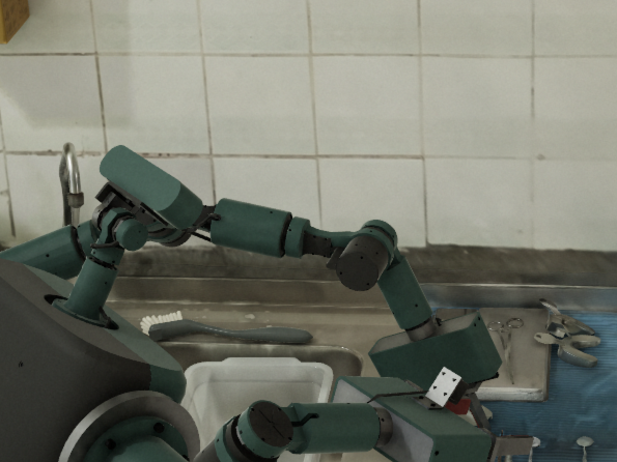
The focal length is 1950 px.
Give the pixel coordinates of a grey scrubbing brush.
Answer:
[274, 334]

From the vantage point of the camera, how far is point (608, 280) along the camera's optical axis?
2770 millimetres

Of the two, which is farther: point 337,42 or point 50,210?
point 50,210

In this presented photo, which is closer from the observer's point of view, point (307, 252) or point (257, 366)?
point (307, 252)

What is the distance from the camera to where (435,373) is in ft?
8.001

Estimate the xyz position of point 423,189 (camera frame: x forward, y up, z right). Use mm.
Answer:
(2756, 60, 163)

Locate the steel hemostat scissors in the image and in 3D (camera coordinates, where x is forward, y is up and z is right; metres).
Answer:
[511,375], at (2.622, -0.195, 0.274)

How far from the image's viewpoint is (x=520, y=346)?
268.8cm

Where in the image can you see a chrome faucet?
(71, 162)

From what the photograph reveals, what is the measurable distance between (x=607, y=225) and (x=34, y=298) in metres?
0.932

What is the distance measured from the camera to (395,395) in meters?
1.853

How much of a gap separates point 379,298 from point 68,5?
2.001 ft

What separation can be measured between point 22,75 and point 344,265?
68.1 centimetres

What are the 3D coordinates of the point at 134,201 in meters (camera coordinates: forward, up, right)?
(2.165, 0.033, -0.193)

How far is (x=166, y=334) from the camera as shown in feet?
9.165

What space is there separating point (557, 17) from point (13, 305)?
0.889 m

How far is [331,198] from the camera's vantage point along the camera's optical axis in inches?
109.60

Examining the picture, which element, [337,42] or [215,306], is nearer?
[337,42]

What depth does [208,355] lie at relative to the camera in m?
2.794

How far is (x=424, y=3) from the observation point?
2.634 m
